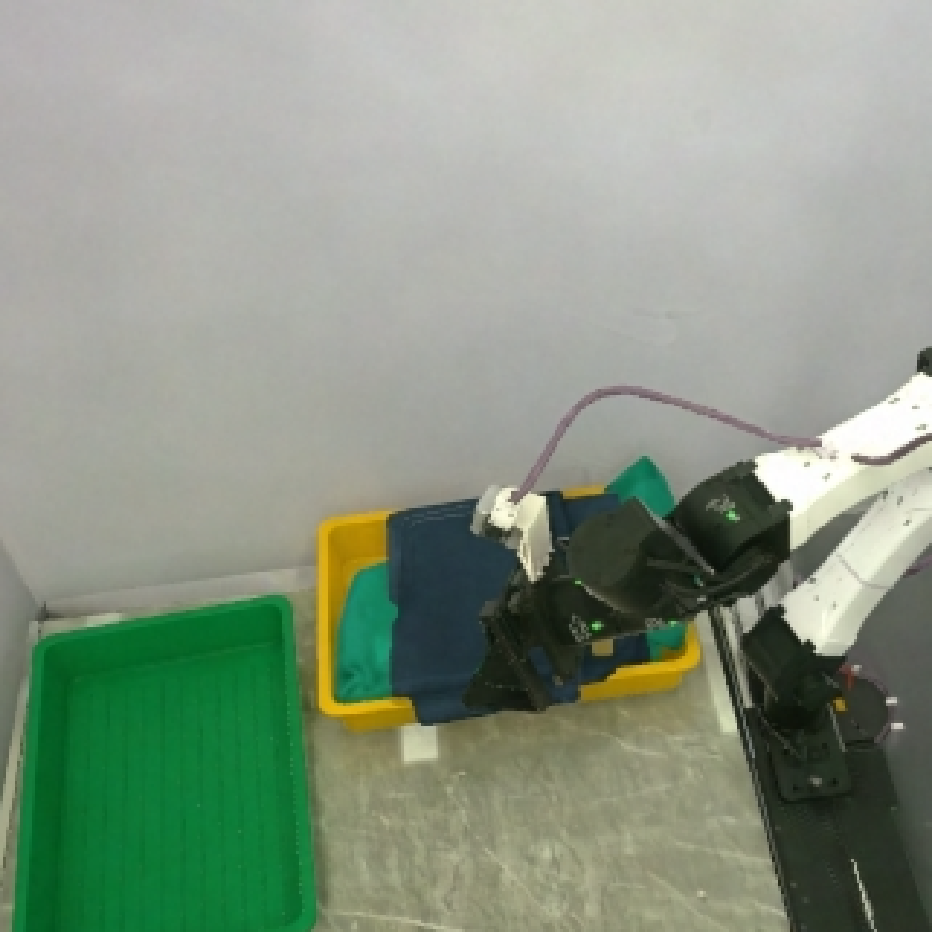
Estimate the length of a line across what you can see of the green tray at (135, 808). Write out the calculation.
Physical size ≈ 25.6 cm
Opposite edges: (20, 808), (307, 785)
Size in the image = sqrt((307 - 20)^2 + (808 - 785)^2) = 288 px
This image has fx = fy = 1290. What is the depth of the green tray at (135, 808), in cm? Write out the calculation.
Distance = focal length * physical size / size in the image = 1290 * 25.6 / 288 = 114.7 cm
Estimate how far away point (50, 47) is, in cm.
96.0
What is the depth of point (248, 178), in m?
1.073
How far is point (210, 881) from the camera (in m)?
1.185
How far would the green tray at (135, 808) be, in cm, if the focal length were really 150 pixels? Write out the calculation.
Distance = focal length * physical size / size in the image = 150 * 25.6 / 288 = 13.3 cm
